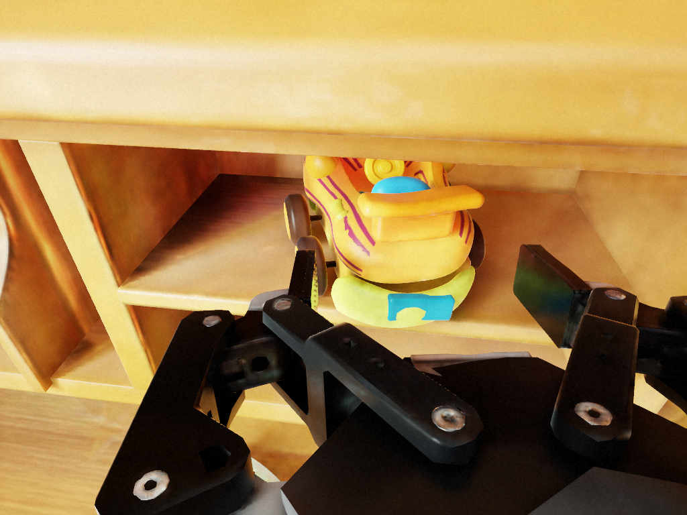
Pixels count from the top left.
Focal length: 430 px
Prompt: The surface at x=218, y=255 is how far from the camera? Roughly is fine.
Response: Around 9 inches.

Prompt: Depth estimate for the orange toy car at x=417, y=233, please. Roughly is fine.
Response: Around 7 inches.

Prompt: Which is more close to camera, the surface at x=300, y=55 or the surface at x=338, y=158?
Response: The surface at x=300, y=55.

